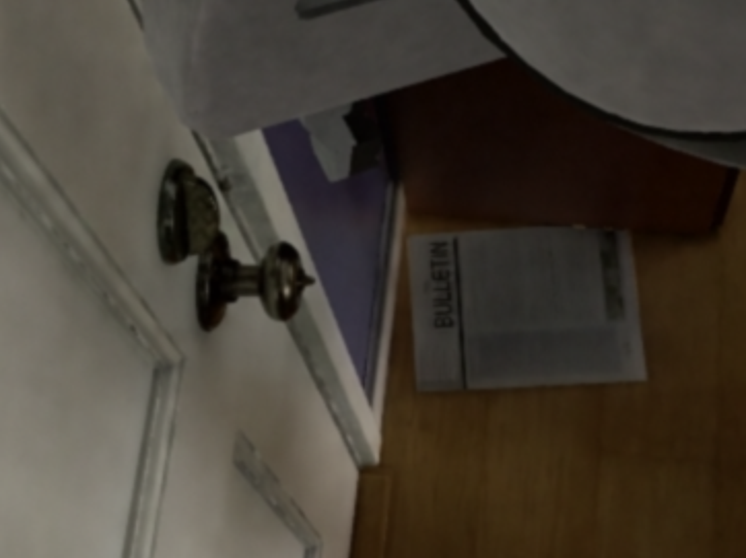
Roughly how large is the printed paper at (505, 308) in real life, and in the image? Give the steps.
Physical span ≈ 28.1 cm
Edge pixels: (412, 313), (636, 301)
Span in the image = √((636 - 412)² + (313 - 301)²) = 224 px
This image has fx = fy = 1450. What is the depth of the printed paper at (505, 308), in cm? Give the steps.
Distance from the camera = focal length × physical span / span in the image = 1450 × 28.1 / 224 = 181.9 cm
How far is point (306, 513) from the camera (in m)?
1.41
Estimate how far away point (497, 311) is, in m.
1.85
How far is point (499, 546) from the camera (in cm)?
173.3
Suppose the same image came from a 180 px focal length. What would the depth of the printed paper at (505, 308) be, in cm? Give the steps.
Distance from the camera = focal length × physical span / span in the image = 180 × 28.1 / 224 = 22.6 cm
